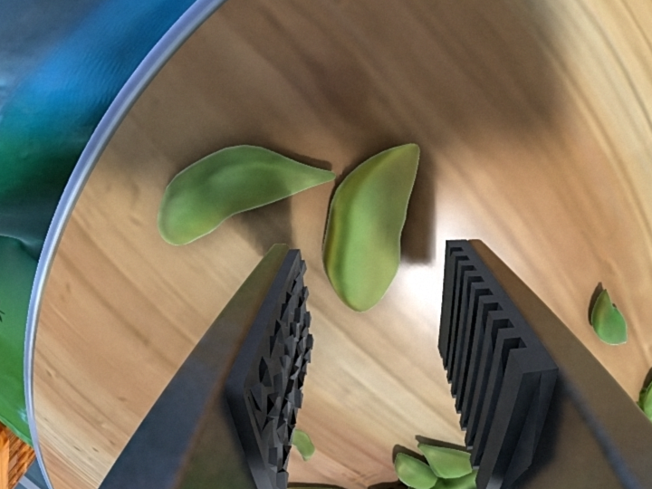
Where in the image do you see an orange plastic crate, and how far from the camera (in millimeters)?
(12,467), 404 millimeters

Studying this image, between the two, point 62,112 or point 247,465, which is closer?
point 247,465

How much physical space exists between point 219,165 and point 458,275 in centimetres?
5.4

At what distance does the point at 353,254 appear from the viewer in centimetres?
8.2

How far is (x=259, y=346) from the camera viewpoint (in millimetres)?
40

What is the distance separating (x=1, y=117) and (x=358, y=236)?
0.520 ft

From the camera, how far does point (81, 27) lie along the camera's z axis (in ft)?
0.39

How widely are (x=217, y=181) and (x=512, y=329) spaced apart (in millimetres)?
65

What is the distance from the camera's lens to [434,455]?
0.353ft

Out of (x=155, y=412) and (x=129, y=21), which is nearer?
(x=155, y=412)

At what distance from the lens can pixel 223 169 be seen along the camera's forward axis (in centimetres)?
7.8

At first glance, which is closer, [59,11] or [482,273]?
[482,273]

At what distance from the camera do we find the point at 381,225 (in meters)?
0.08

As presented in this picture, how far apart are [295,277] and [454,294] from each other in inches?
1.07

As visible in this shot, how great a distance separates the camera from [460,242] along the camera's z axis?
0.06m

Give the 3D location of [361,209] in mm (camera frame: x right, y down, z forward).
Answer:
(7, -7, 78)

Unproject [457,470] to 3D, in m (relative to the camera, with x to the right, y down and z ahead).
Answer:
(0.044, 0.079, 0.107)

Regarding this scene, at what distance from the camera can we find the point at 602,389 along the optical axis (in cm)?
2.6
